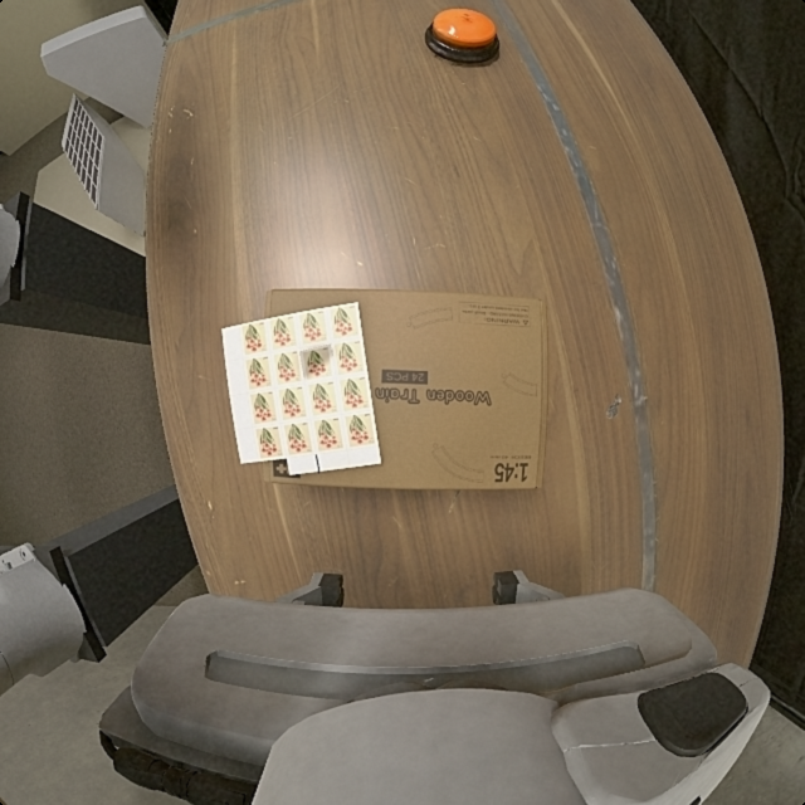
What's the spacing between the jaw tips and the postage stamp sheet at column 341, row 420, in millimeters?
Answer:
123 millimeters
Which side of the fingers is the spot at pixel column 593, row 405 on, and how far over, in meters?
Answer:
Right by 0.173 meters
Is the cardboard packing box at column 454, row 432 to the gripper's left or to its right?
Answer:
Right
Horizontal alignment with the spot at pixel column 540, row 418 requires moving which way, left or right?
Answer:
Right
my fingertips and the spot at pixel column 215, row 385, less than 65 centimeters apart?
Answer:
Yes
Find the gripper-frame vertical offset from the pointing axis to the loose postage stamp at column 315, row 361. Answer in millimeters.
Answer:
Up by 120 millimeters
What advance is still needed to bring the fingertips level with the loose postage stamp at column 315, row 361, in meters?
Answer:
0.075 meters
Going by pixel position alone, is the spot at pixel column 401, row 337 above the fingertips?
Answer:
Yes
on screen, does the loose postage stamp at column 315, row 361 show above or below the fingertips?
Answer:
Above
